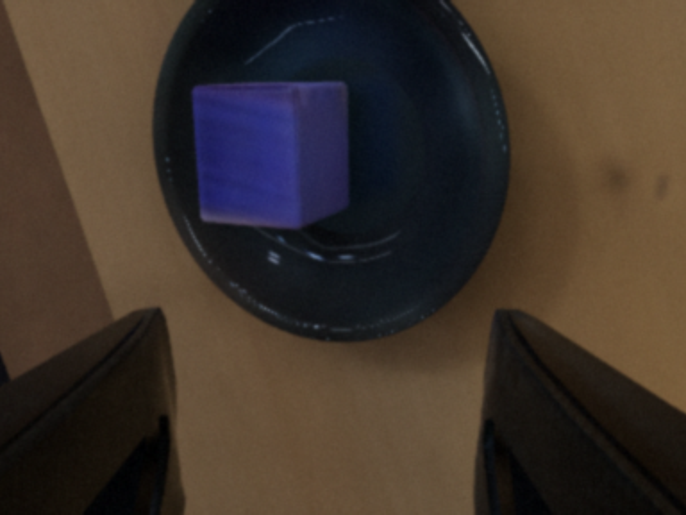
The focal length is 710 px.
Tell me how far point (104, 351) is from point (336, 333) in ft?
0.368

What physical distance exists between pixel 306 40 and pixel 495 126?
0.190ft

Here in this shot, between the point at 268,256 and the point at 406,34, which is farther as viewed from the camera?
the point at 268,256

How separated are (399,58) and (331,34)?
0.73 inches

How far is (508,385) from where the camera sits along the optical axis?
6.6 centimetres

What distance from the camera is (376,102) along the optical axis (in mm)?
174

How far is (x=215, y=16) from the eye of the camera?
16.9 centimetres

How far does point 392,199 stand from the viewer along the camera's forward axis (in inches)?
7.01

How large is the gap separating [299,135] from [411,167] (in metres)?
0.033

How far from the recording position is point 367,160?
17.8 cm

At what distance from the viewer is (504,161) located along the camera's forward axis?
0.479 feet

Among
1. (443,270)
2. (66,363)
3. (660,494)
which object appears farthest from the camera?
(443,270)

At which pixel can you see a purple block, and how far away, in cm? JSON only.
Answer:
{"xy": [302, 140], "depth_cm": 15.6}

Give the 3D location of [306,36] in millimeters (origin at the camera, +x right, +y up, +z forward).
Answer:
(-9, 55, 176)

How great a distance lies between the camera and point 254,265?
0.620 ft

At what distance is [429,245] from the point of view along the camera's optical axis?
0.172 metres

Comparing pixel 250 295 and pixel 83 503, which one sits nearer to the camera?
pixel 83 503

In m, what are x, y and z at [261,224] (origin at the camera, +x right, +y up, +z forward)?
(-0.018, 0.008, 0.162)
